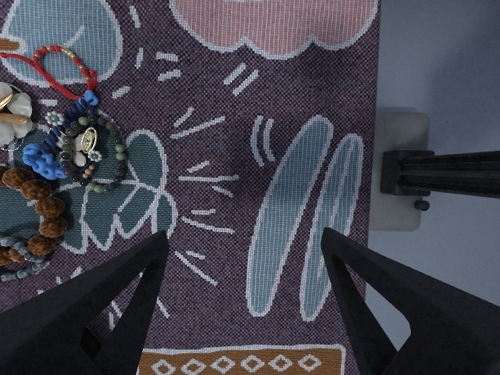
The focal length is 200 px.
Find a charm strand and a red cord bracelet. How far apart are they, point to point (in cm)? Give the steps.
Charm strand: pixel (87, 147), depth ≈ 19.1 cm
Red cord bracelet: pixel (73, 56), depth ≈ 19.4 cm
Offset in the image plane ≈ 8.8 cm
Depth offset = 19.4 - 19.1 = 0.3 cm
Straight-line distance = √(offset in the image plane² + depth offset²) = √(8.8² + 0.3²) = 8.8 cm
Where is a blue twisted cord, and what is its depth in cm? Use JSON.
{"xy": [37, 159], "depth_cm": 18.8}
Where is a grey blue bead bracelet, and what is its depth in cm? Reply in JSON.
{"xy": [29, 270], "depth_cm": 20.8}
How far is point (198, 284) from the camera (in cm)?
22.2
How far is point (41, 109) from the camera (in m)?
0.203
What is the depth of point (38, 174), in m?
0.208
